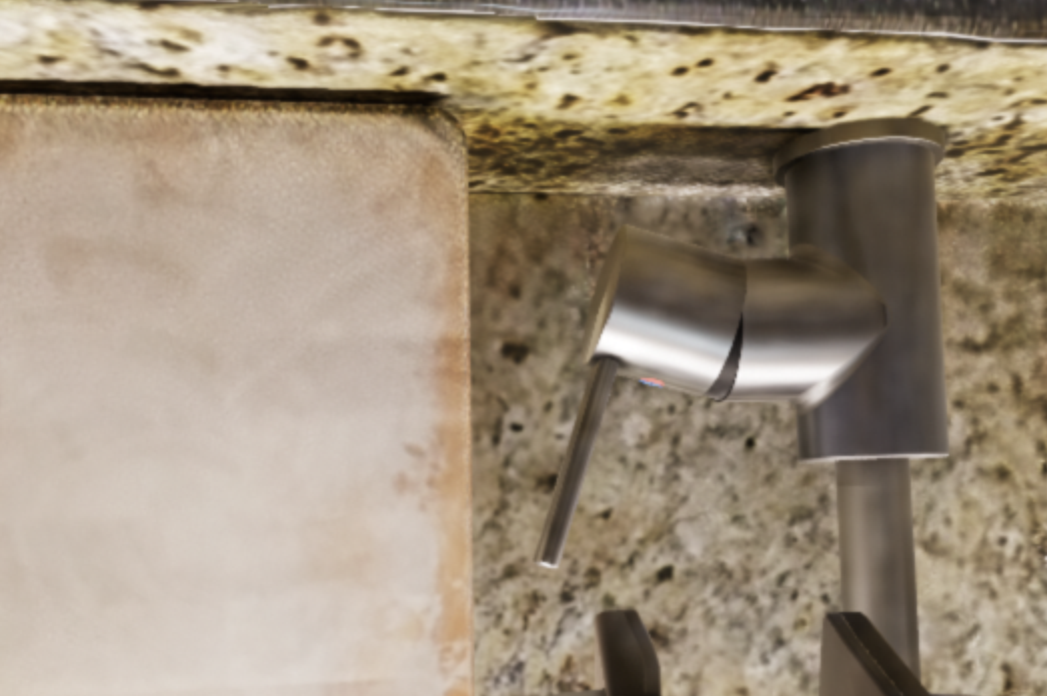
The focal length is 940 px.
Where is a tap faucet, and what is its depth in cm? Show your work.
Location: (881, 375)
Opposite edges: (821, 130), (826, 461)
Apparent size = √((826 − 821)² + (461 − 130)²) = 331 px
Physical size ≈ 10.4 cm
Distance from the camera = focal length × physical size ÷ apparent size = 940 × 10.4 ÷ 331 = 29.5 cm
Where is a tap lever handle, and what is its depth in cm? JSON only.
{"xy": [669, 327], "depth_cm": 28.2}
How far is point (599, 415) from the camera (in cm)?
28.9
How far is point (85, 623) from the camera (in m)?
0.26
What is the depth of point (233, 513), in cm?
26.4
